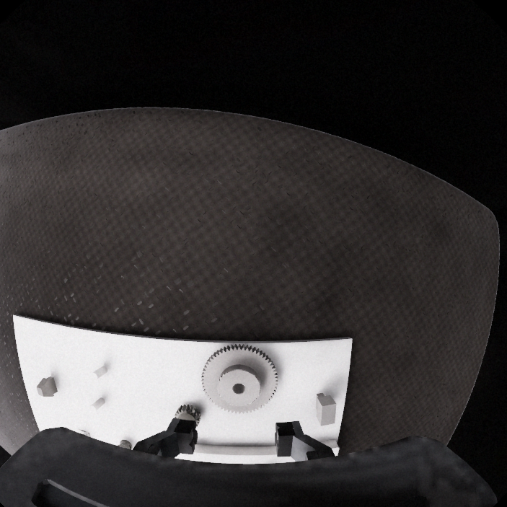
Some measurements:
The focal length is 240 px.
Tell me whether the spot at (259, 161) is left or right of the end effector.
Right.

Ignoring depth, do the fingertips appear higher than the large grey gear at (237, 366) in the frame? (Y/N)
N.

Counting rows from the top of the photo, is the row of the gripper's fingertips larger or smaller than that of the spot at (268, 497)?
Smaller.

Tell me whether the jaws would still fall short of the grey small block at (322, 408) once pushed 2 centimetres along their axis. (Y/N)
Y.

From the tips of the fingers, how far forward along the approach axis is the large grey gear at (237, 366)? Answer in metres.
Roughly 0.045 metres.

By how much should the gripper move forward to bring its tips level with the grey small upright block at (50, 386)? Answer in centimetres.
Roughly 4.9 centimetres.

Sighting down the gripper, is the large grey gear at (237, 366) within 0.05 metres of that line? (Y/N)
Y.

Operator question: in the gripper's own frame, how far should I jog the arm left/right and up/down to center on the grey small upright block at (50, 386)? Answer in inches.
Left 8.3 inches, then down 1.1 inches.

